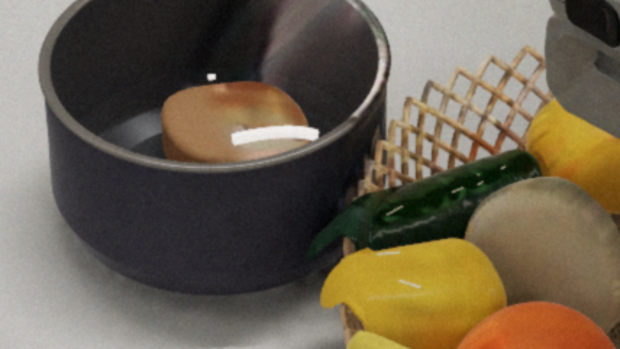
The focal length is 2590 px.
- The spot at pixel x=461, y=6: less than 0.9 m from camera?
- Nope
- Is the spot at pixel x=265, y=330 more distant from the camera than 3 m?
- Nope
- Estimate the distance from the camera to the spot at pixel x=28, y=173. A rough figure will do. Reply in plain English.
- That's 1.27 m.
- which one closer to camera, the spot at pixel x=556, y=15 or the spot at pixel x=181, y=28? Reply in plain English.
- The spot at pixel x=556, y=15.
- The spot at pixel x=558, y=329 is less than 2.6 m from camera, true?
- Yep
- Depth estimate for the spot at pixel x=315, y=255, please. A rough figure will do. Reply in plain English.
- The spot at pixel x=315, y=255 sits about 1.14 m away.
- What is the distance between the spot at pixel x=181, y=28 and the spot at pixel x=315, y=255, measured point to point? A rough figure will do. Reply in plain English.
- Somewhere around 0.18 m.
